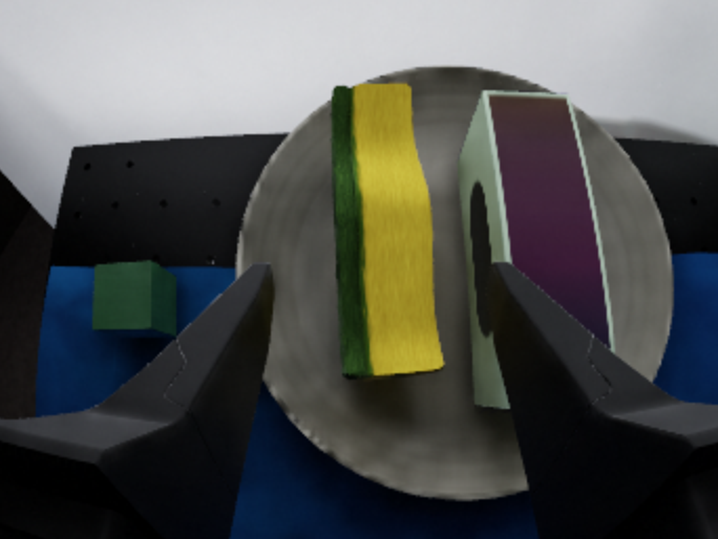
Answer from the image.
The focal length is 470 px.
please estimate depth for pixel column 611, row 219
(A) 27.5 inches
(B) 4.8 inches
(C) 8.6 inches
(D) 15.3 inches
C
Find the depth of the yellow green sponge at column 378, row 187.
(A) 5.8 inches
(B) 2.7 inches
A
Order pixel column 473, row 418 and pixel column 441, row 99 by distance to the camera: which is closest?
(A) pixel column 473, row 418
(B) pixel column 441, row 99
A
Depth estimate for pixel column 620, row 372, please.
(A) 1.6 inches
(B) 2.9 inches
B
